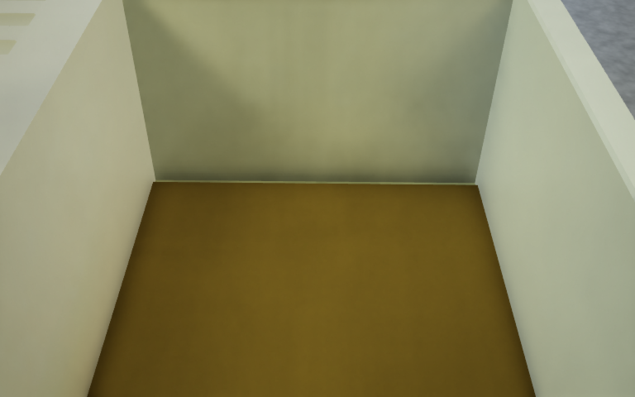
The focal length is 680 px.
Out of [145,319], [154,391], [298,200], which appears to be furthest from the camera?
[298,200]

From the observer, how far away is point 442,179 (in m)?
0.313

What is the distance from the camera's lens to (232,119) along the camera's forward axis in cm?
29.1

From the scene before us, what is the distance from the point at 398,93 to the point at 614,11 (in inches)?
52.83

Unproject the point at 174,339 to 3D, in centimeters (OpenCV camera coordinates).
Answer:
(-5.0, 5.0, 24.1)

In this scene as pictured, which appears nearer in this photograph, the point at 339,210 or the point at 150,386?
the point at 150,386

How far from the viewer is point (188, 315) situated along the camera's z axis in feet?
0.819

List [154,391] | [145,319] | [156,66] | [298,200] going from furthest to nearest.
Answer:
[298,200], [156,66], [145,319], [154,391]

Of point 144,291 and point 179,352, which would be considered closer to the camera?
point 179,352

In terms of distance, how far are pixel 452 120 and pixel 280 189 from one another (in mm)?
81

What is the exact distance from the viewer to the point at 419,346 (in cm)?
24.0

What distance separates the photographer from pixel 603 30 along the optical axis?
1369mm

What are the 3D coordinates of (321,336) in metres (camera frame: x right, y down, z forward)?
(0.001, 0.049, 0.243)

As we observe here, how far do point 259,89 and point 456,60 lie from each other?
8.1 centimetres

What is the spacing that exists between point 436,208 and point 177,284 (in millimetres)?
114

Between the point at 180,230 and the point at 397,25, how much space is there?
4.74 inches

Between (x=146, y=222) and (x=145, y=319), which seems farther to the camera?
(x=146, y=222)

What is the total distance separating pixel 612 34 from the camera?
1.356m

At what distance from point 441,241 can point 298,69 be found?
0.091 meters

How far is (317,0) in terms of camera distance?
0.841ft

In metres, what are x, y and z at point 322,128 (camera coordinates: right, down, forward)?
(0.002, -0.030, 0.294)

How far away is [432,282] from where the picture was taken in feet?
0.864

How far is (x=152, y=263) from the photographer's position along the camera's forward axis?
26.9 centimetres
